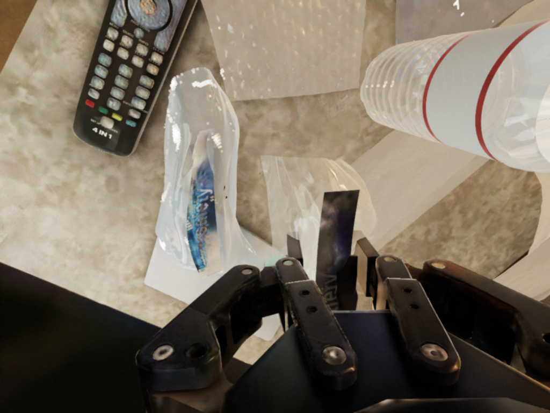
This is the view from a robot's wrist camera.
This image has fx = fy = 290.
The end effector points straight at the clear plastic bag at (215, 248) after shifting 8 cm to the left and 2 cm down.
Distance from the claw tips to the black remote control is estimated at 18 cm.
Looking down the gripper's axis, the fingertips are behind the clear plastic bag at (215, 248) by 5 cm.
